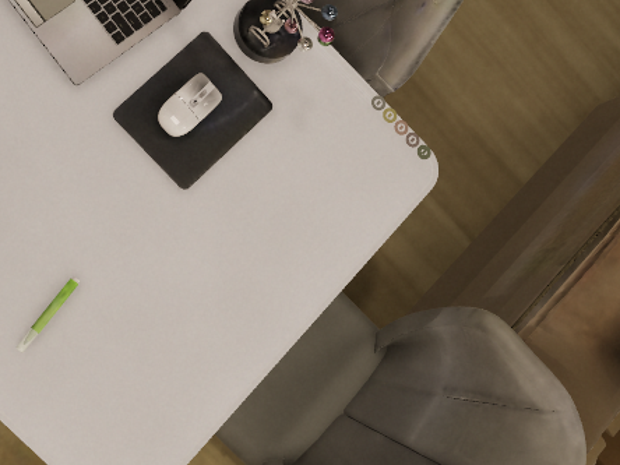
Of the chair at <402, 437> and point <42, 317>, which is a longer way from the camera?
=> The chair at <402, 437>.
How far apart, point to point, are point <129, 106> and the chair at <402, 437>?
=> Approximately 72 cm.
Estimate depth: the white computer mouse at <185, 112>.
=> Approximately 165 cm.
